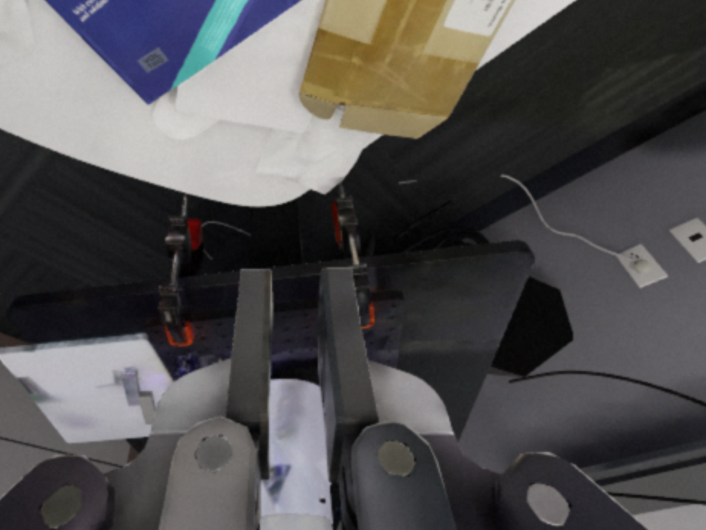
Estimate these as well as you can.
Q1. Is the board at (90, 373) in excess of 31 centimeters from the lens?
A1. Yes.

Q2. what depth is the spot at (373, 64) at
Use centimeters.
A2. ~39.4 centimeters.

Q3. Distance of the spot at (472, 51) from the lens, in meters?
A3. ~0.417 meters.

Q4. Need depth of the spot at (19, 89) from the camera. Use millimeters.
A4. ~405 millimeters.

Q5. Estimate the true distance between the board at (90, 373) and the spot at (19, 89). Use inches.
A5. ~14.1 inches.

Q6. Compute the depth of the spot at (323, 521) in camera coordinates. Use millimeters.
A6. ~484 millimeters.

